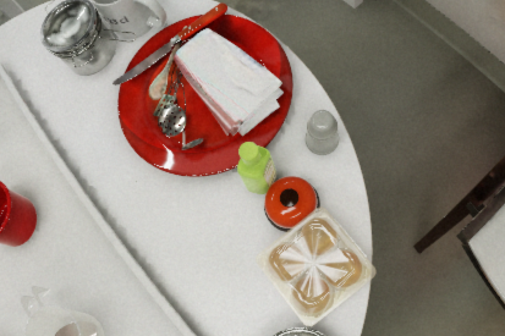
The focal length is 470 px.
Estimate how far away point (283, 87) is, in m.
0.636
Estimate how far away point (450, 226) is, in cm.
96.4
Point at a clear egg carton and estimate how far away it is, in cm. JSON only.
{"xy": [329, 269], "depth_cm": 48.2}
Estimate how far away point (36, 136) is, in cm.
72.2
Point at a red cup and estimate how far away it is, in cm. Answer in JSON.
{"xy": [15, 210], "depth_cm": 60.6}
